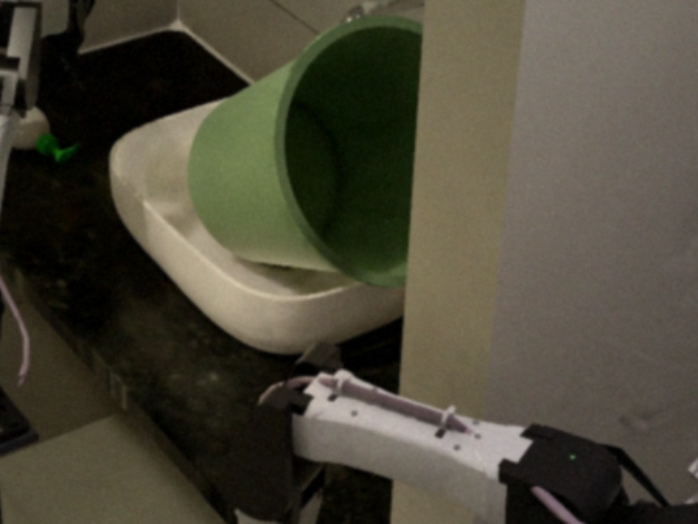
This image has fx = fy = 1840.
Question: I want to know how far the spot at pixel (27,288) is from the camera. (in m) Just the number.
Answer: 2.34

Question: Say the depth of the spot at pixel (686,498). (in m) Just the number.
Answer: 1.72

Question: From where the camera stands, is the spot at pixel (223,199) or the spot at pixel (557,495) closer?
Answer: spot at pixel (557,495)

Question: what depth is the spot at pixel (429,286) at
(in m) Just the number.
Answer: 1.48

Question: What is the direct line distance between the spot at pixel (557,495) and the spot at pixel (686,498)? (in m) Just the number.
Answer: 0.45

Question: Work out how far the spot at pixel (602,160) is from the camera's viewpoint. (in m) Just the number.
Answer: 1.39

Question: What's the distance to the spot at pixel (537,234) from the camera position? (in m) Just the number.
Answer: 1.39

